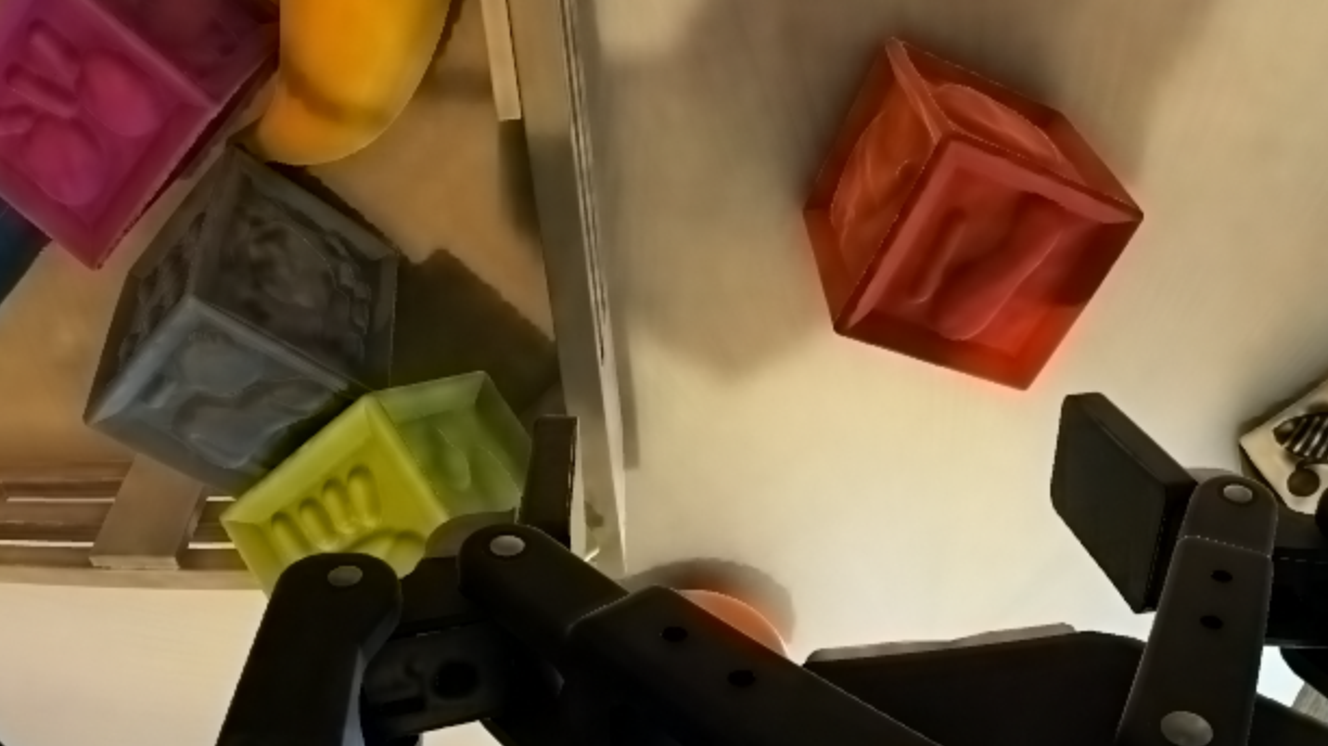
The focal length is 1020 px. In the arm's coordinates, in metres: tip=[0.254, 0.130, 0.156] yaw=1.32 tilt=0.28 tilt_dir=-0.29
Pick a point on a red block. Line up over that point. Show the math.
Red block: at (945, 202)
Going straight down, the gripper lands at: (749, 172)
Gap right in the picture ≈ 0.036 m
Gap up in the picture ≈ 0.018 m, after correcting for the viewing angle (in raw pixels, the point is below the landing spot)
Picture right, in the arm's axes = (cos(yaw), sin(yaw)) = (cos(1.32), sin(1.32)) = (0.248, 0.969)
Picture up, in the arm's axes = (-sin(yaw), cos(yaw)) = (-0.969, 0.248)
Move = gap right × picture right + gap up × picture up = 0.036 × (0.248, 0.969) + 0.018 × (-0.969, 0.248) = (-0.009, 0.039) m
New position = tip + move = (0.254, 0.130) + (-0.009, 0.039) = (0.245, 0.169) m
Length of the move = √((-0.009)² + 0.039²) = 0.040 m
Lined up before the move (within 0.02 m)? 0.040 ≥ 0.02, so no
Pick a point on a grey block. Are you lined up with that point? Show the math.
Grey block: at (283, 302)
Going straight down, the gripper lands at: (749, 172)
Gap right in the picture ≈ -0.109 m
Gap up in the picture ≈ -0.002 m
Picture right, in the arm's axes = (cos(yaw), sin(yaw)) = (cos(1.32), sin(1.32)) = (0.248, 0.969)
Picture up, in the arm's axes = (-sin(yaw), cos(yaw)) = (-0.969, 0.248)
Move = gap right × picture right + gap up × picture up = -0.109 × (0.248, 0.969) + (-0.002) × (-0.969, 0.248) = (-0.025, -0.106) m
New position = tip + move = (0.254, 0.130) + (-0.025, -0.106) = (0.229, 0.024) m
Length of the move = √((-0.025)² + (-0.106)²) = 0.109 m
Lined up (within 0.02 m)? 0.109 ≥ 0.02, so no
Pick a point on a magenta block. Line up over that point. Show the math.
Magenta block: at (133, 46)
Going straight down, the gripper lands at: (749, 172)
Gap right in the picture ≈ -0.126 m
Gap up in the picture ≈ 0.063 m
Picture right, in the arm's axes = (cos(yaw), sin(yaw)) = (cos(1.32), sin(1.32)) = (0.248, 0.969)
Picture up, in the arm's axes = (-sin(yaw), cos(yaw)) = (-0.969, 0.248)
Move = gap right × picture right + gap up × picture up = -0.126 × (0.248, 0.969) + 0.063 × (-0.969, 0.248) = (-0.092, -0.106) m
New position = tip + move = (0.254, 0.130) + (-0.092, -0.106) = (0.162, 0.024) m
Length of the move = √((-0.092)² + (-0.106)²) = 0.140 m
Lined up before the move (within 0.02 m)? 0.140 ≥ 0.02, so no
